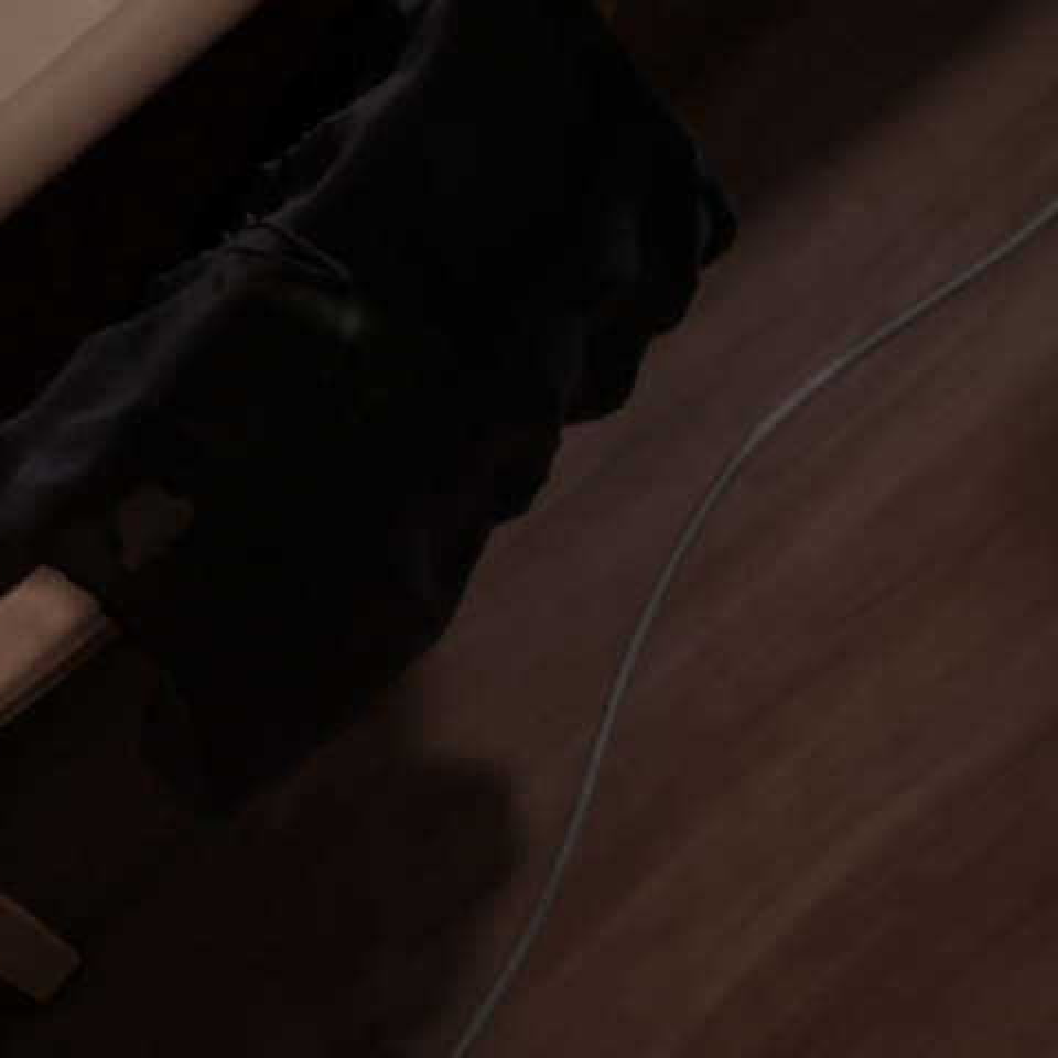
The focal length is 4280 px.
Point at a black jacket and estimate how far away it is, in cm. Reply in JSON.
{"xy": [347, 503], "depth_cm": 130.5}
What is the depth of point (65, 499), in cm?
129.4
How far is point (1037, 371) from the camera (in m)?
2.153
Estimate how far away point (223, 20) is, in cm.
142.1
